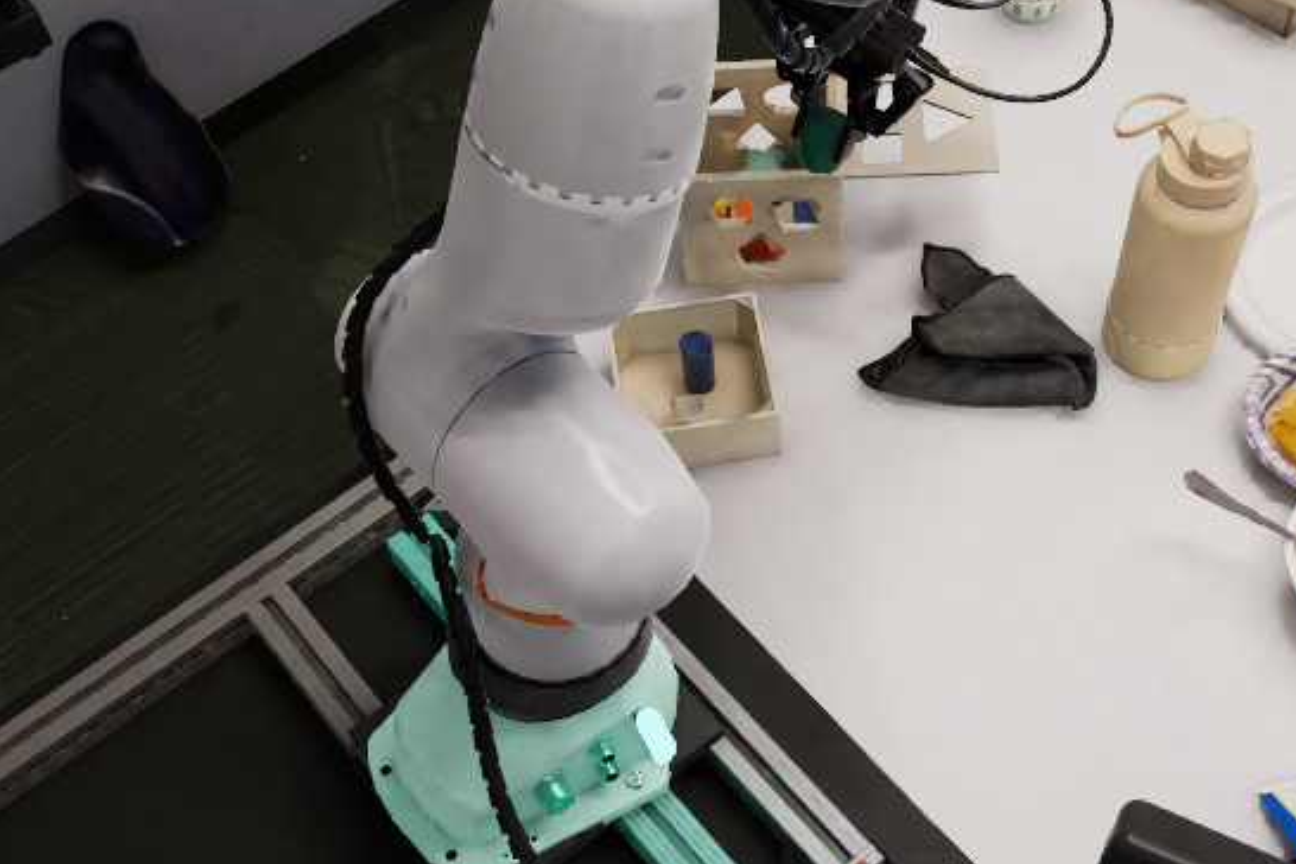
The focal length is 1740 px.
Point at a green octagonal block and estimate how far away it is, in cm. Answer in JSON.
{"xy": [815, 143], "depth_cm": 138.3}
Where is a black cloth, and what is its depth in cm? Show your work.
Pixel: (1002, 321)
Edges: (911, 317), (1091, 403)
Span in pixels = sqrt((1091 - 911)^2 + (403 - 317)^2) = 199 px
Real span ≈ 16.8 cm
Depth = focal length * real span / span in pixels = 1740 * 16.8 / 199 = 146.9 cm
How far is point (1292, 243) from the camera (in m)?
1.543
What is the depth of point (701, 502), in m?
0.890
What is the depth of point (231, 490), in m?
2.426
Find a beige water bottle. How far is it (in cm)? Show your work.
Pixel: (1180, 290)
Edges: (1120, 257), (1229, 284)
Span in pixels = sqrt((1229 - 1120)^2 + (284 - 257)^2) = 112 px
Real span ≈ 8.7 cm
Depth = focal length * real span / span in pixels = 1740 * 8.7 / 112 = 135.2 cm
